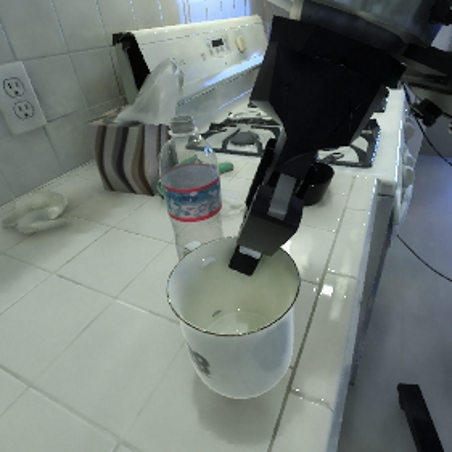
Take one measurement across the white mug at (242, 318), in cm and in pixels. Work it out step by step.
Actual size ≈ 7.9 cm
Edge pixels: (172, 310), (292, 324)
Apparent size = √((292 - 172)² + (324 - 310)²) = 121 px
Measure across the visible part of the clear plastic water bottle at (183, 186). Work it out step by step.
Actual size ≈ 6.0 cm
Edge pixels: (162, 190), (220, 181)
Apparent size = √((220 - 162)² + (190 - 181)²) = 59 px
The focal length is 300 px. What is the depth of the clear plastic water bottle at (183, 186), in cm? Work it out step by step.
Distance from the camera = focal length · actual size / apparent size = 300 · 6.0 / 59 = 30.5 cm
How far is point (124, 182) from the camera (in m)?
0.561
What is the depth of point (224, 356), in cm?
18.6
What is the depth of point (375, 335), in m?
1.300
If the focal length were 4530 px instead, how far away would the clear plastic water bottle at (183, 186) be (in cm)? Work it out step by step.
Distance from the camera = focal length · actual size / apparent size = 4530 · 6.0 / 59 = 460.7 cm
